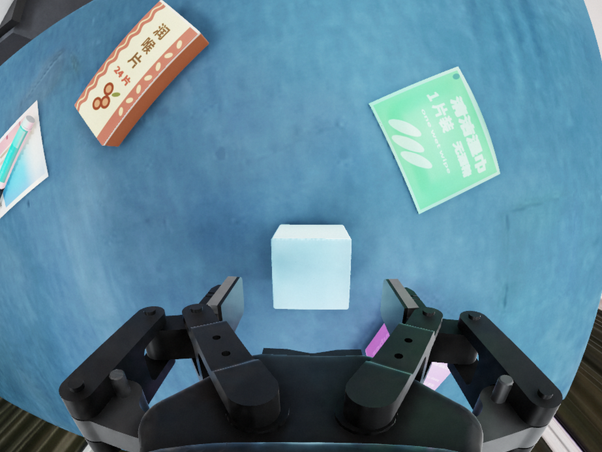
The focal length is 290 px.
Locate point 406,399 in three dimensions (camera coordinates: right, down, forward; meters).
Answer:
(0.026, 0.043, 0.060)

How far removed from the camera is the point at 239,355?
0.071 metres

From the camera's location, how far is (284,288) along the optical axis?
0.183 m

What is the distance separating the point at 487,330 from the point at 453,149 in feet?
0.534

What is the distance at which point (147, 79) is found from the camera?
0.182 metres

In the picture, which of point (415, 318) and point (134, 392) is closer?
point (134, 392)

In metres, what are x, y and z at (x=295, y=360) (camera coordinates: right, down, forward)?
(-0.002, 0.039, 0.078)

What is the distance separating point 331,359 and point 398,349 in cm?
2.0

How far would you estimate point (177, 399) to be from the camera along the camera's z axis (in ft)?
0.193

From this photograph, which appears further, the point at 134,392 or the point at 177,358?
the point at 177,358

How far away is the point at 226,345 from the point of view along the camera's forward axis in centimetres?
7.5

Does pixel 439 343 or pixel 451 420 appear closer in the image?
pixel 451 420

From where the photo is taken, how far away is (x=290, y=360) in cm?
7.8

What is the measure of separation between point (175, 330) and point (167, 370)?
1.8 cm

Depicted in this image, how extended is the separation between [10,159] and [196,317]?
333mm

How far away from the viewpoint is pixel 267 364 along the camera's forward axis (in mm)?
76

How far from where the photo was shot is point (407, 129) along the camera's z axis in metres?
0.202
